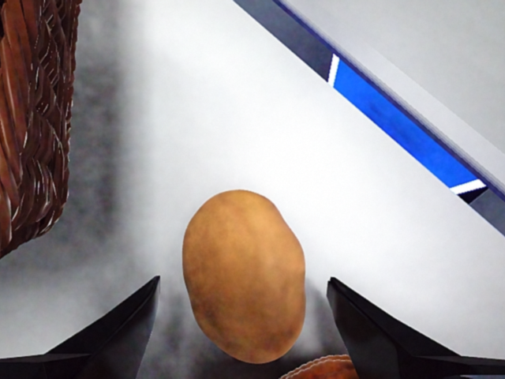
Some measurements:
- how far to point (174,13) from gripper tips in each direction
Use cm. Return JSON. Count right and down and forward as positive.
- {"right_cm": -5.6, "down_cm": -16.4, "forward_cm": 15.4}
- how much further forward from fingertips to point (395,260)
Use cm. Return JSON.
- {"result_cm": 2.4}
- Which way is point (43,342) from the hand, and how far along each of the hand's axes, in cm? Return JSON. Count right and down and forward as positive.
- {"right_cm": -14.3, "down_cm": 7.5, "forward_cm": 3.5}
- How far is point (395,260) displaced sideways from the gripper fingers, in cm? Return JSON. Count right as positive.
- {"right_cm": 9.3}
